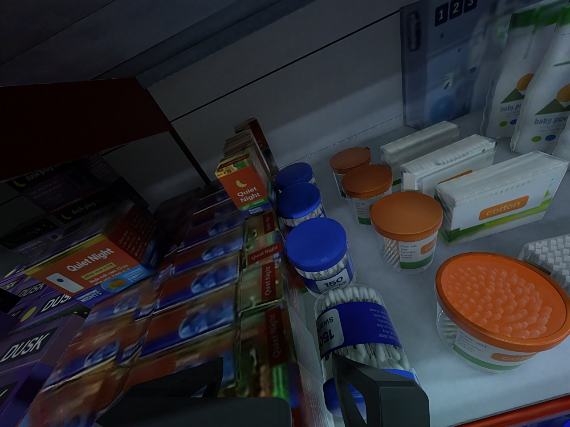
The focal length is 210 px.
Q: Tell me how far into the scene the point at [256, 135] sits, measured from the camera. Report lengths in metres.
A: 0.423 m
Q: How far back is the point at [528, 21] relative to the point at [178, 318], as seen by the camera, in metres?
A: 0.052 m
Q: In this picture, how far from the camera is the wide red box located at [67, 267], in metres?
A: 0.259 m
Q: How far are the wide red box located at [67, 267] and the point at [381, 410] from each other, in metres?
A: 0.354 m
